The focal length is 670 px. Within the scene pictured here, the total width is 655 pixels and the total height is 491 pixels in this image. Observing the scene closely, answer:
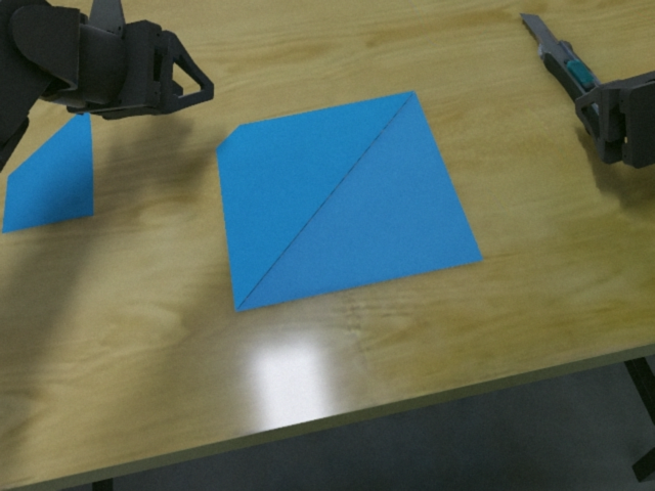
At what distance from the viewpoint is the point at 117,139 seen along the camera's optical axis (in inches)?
26.03

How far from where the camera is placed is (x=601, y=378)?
126.6cm

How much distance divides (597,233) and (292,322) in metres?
0.271

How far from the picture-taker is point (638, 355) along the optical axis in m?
0.527

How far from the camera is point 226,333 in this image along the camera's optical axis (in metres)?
0.536

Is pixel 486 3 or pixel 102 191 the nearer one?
pixel 102 191

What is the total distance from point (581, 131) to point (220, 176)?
345mm

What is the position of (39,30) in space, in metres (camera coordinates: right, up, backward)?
(-0.195, 0.145, -0.450)

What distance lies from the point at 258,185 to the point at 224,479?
2.501ft

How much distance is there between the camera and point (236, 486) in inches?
46.93

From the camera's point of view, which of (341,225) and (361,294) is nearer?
(361,294)

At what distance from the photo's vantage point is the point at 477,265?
0.559 meters

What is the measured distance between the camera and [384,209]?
0.594m

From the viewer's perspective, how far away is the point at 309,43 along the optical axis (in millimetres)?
725

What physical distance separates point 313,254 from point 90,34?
245mm

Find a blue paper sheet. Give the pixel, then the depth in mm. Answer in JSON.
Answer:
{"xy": [290, 163], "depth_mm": 630}

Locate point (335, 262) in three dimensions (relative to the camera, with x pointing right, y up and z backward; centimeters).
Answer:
(0.7, -1.4, -56.6)
